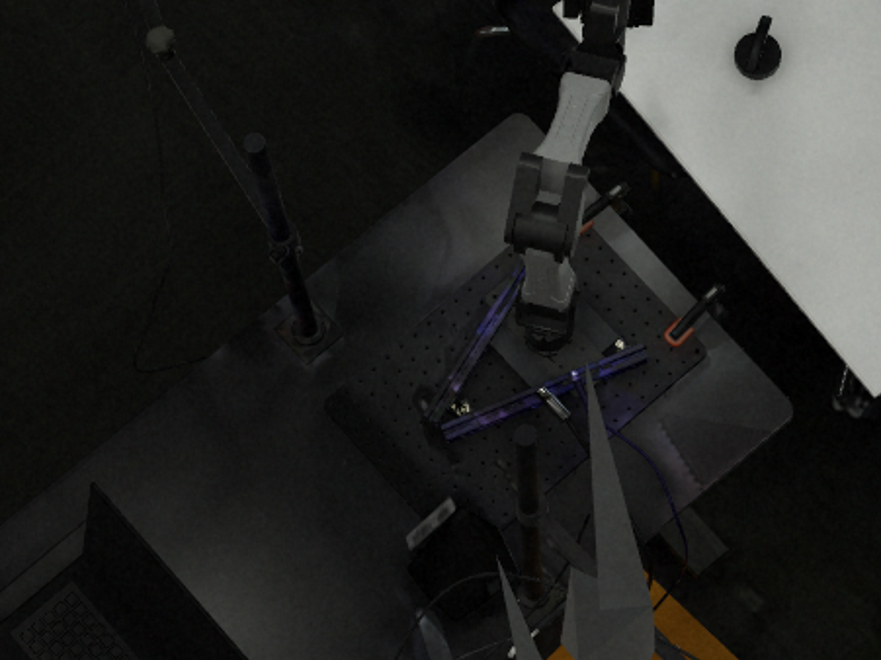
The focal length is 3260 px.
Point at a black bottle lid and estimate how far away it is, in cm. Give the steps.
Pixel: (758, 61)
Opposite edges: (734, 56), (778, 43)
Size in the image = √((778 − 734)² + (56 − 43)²) = 46 px
Actual size ≈ 6.7 cm
Depth = focal length × actual size ÷ size in the image = 3260 × 6.7 ÷ 46 = 474.8 cm
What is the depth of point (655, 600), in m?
5.293
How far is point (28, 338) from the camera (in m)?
5.473
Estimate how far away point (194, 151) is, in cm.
556.2
